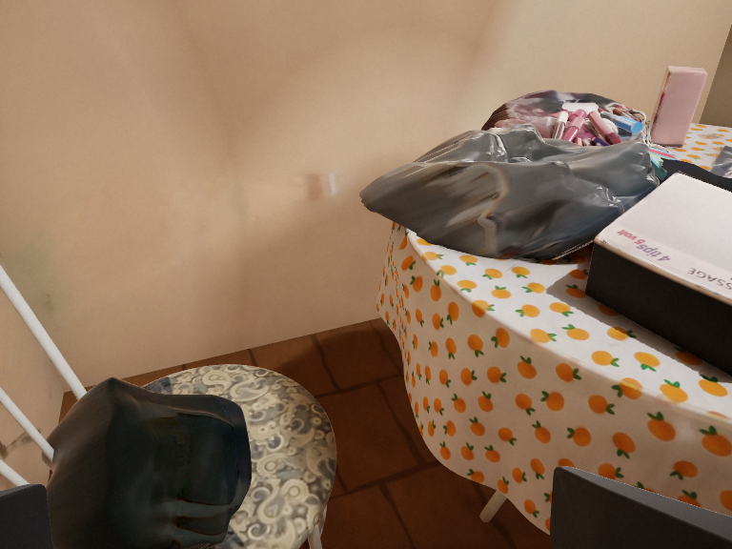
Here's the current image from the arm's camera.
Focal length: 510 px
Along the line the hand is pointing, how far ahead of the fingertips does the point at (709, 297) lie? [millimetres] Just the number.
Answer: 298
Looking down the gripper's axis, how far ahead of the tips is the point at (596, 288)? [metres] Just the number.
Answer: 0.378
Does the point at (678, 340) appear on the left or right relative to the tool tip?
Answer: right
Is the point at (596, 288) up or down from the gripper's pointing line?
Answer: down
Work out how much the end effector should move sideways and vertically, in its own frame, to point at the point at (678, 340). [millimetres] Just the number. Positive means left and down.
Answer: [-268, 69]
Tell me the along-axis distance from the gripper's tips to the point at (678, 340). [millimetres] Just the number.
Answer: 319
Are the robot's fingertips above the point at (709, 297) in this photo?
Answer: No.
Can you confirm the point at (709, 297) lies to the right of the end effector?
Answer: Yes.
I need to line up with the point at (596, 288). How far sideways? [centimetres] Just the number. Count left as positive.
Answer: -22.5
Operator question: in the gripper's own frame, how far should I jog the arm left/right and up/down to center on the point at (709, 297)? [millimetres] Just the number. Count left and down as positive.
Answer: [-275, 28]
